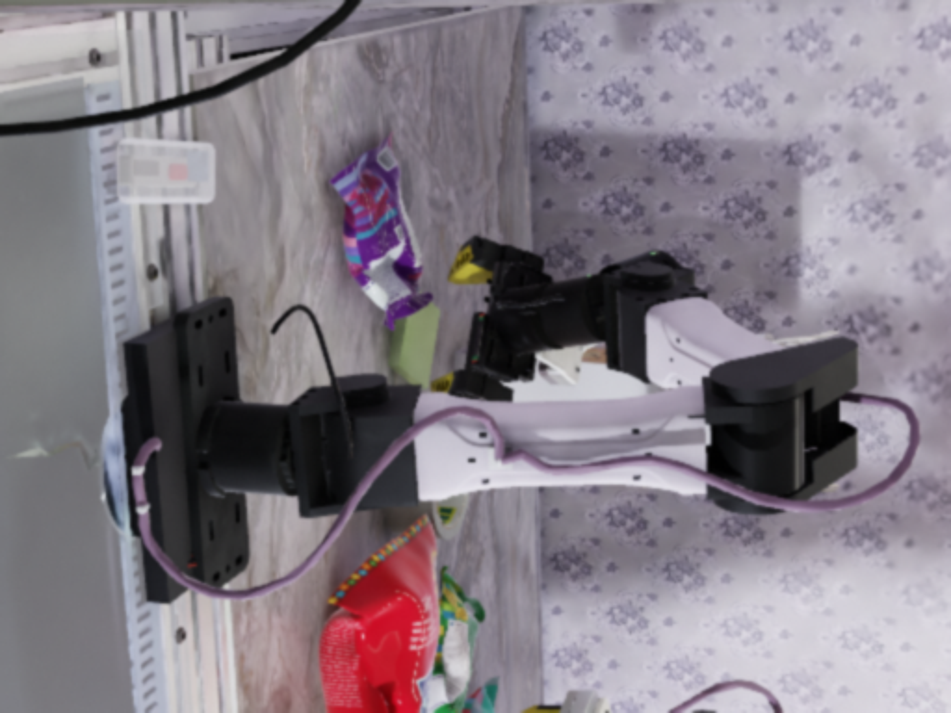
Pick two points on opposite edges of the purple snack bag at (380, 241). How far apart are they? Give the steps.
True size: about 14.4 cm
Edges: (360, 155), (399, 319)
Apparent size = sqrt((399 - 360)^2 + (319 - 155)^2) = 169 px
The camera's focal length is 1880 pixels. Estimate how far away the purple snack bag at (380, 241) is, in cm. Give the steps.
Depth = focal length * true size / apparent size = 1880 * 14.4 / 169 = 160.2 cm
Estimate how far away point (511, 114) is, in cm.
193.5
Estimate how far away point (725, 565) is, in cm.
204.7
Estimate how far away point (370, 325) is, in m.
1.618
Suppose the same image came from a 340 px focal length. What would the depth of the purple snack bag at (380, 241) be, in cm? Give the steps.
Depth = focal length * true size / apparent size = 340 * 14.4 / 169 = 29.0 cm
